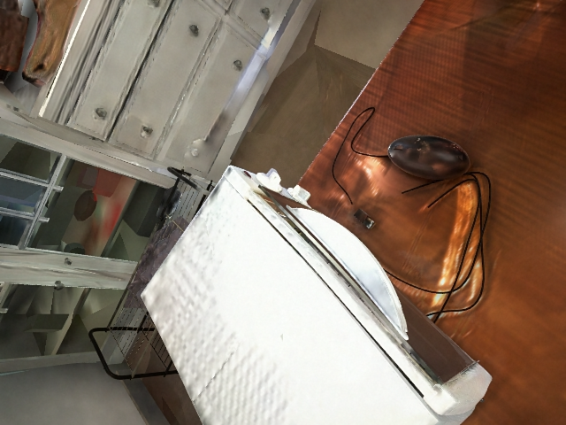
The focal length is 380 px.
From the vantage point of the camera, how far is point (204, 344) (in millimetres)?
438

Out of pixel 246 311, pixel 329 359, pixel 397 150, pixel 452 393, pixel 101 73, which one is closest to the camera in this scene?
pixel 452 393

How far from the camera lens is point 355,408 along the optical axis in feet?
1.063

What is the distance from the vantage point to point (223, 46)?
1.590m

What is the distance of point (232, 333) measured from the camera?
0.419 meters

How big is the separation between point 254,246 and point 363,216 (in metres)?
0.209

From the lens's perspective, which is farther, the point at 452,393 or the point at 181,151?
the point at 181,151

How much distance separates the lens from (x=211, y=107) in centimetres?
168.0

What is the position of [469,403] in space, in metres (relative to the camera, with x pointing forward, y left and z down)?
(0.309, -0.153, 0.157)

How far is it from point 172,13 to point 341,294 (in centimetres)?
139.8

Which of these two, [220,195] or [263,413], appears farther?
[220,195]

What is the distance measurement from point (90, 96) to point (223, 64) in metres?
0.573

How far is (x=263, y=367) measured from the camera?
38.6 centimetres

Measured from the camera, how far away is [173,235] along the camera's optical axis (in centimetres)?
151.8

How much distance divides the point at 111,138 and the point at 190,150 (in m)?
0.354

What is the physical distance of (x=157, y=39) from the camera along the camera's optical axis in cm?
139.3

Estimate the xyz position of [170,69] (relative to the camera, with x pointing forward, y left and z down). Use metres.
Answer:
(1.466, 0.441, -0.558)
